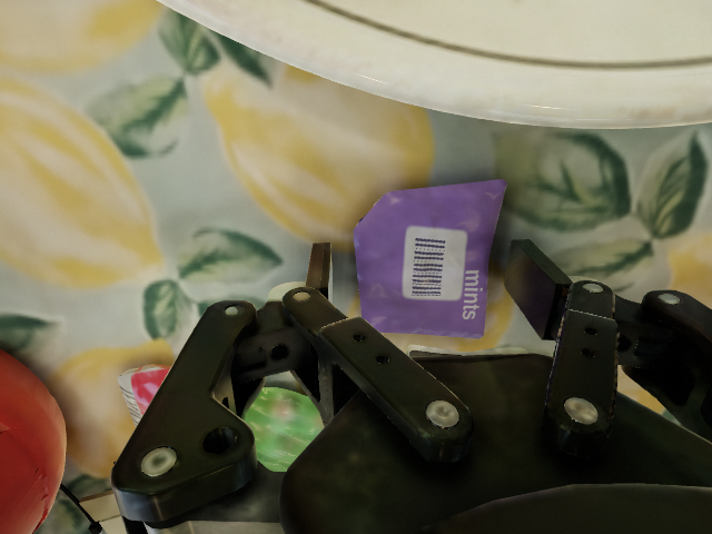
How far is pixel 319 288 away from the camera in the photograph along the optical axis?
0.428 feet

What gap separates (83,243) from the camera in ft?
0.520

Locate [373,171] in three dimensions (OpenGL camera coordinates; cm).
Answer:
(0.6, 3.4, -15.2)

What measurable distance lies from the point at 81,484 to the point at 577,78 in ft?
0.893

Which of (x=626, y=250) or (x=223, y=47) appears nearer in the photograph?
(x=223, y=47)

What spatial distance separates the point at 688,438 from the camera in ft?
0.262

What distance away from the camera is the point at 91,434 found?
20.3cm

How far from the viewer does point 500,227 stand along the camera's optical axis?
164 mm

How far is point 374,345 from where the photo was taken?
94 millimetres

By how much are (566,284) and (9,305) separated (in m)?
0.206

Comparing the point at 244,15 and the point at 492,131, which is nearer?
the point at 244,15

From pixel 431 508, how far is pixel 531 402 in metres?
0.033

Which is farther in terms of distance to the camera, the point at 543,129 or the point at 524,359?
the point at 543,129

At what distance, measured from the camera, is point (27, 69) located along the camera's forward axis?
131mm

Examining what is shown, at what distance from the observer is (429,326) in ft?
0.580

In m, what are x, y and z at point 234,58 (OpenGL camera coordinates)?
(-0.038, 0.065, -0.133)

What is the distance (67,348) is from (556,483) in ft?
0.621

